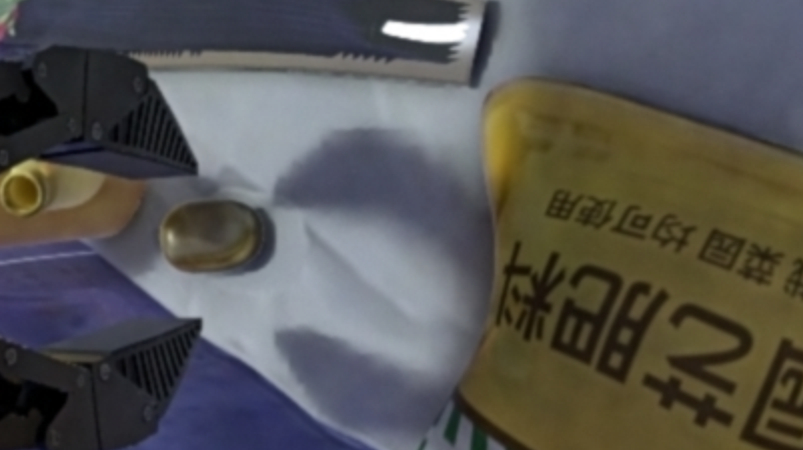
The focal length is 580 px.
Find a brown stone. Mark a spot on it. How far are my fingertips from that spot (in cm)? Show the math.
Where the fingertips would meet: at (168, 247), depth ≈ 20.7 cm
Brown stone: at (229, 247), depth ≈ 23.9 cm
Forward = object depth - fingertip depth = 23.9 - 20.7 = 3.2 cm
Right of the fingertips ≈ 1.6 cm
Down from the fingertips ≈ -0.2 cm
Total distance = √(forward² + right² + down²) = √(3.2² + 1.6² + (-0.2)²) = 3.6 cm
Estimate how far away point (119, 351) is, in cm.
14.5
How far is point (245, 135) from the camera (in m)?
0.250
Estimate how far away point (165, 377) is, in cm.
17.3
